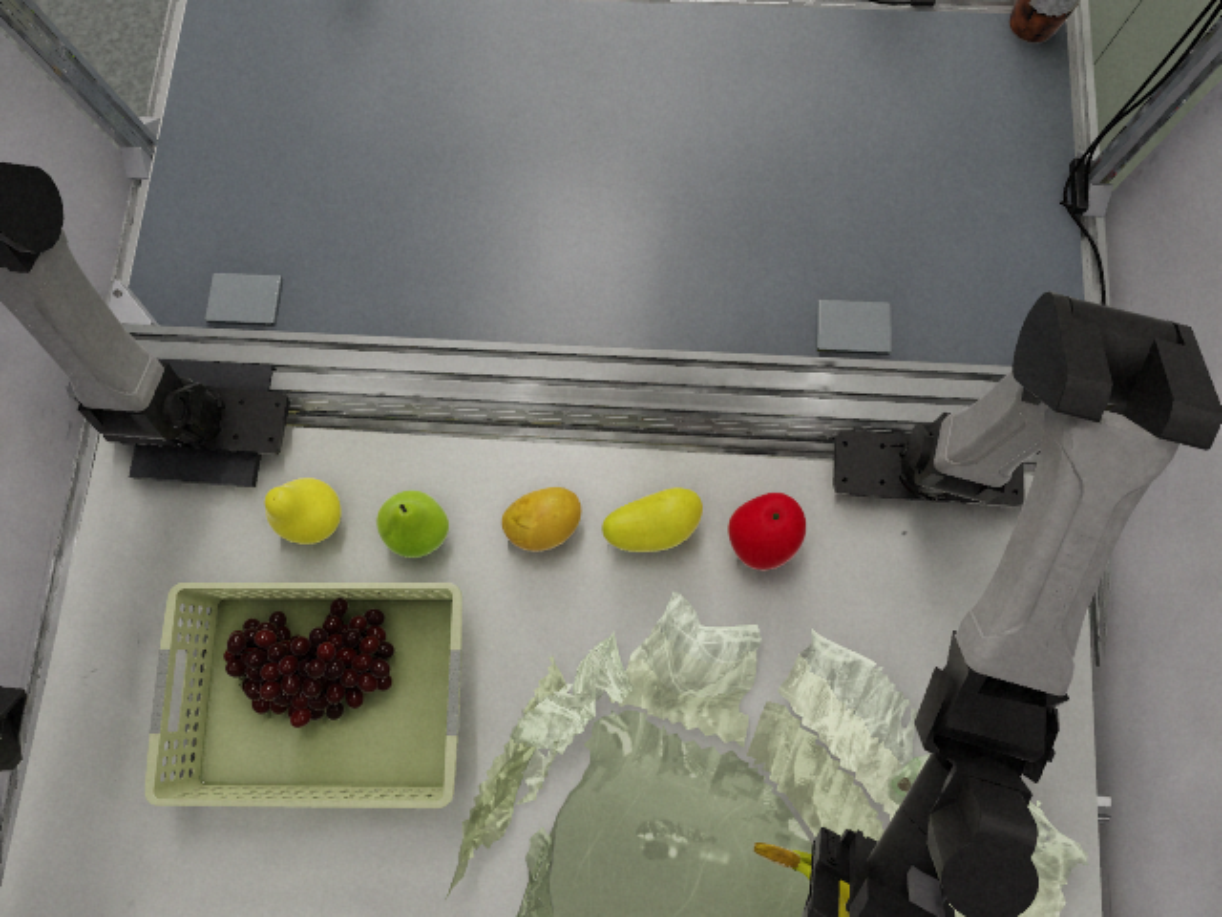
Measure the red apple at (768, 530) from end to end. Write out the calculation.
Real span ≈ 8.0 cm
Opposite edges: (733, 548), (803, 513)
Apparent span = √((803 − 733)² + (548 − 513)²) = 78 px
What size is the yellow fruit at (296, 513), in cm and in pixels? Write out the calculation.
Real span ≈ 7.4 cm
Opposite edges: (269, 523), (339, 500)
Apparent span = √((339 − 269)² + (523 − 500)²) = 74 px
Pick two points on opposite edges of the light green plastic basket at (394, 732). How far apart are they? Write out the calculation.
Real span ≈ 29.8 cm
Opposite edges: (155, 695), (460, 695)
Apparent span = 460 − 155 = 305 px
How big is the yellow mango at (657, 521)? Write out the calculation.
Real span ≈ 10.6 cm
Opposite edges: (605, 539), (702, 507)
Apparent span = √((702 − 605)² + (539 − 507)²) = 102 px
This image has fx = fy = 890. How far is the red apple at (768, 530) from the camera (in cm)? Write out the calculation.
Depth = focal length × real span / apparent span = 890 × 8.0 / 78 = 91.3 cm
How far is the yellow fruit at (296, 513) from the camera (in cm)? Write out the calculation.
Depth = focal length × real span / apparent span = 890 × 7.4 / 74 = 89.0 cm
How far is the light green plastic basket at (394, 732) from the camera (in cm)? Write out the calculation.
Depth = focal length × real span / apparent span = 890 × 29.8 / 305 = 87.0 cm
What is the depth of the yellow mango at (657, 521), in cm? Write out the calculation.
Depth = focal length × real span / apparent span = 890 × 10.6 / 102 = 92.5 cm
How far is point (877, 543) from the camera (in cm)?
96.3
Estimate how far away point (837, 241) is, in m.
1.070
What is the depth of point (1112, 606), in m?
0.955
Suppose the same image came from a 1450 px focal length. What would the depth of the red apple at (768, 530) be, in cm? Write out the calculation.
Depth = focal length × real span / apparent span = 1450 × 8.0 / 78 = 148.7 cm
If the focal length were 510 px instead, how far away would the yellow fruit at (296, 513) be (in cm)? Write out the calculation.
Depth = focal length × real span / apparent span = 510 × 7.4 / 74 = 51.0 cm
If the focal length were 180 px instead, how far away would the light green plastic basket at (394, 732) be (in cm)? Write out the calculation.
Depth = focal length × real span / apparent span = 180 × 29.8 / 305 = 17.6 cm
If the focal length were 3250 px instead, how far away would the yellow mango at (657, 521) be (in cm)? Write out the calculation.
Depth = focal length × real span / apparent span = 3250 × 10.6 / 102 = 337.7 cm
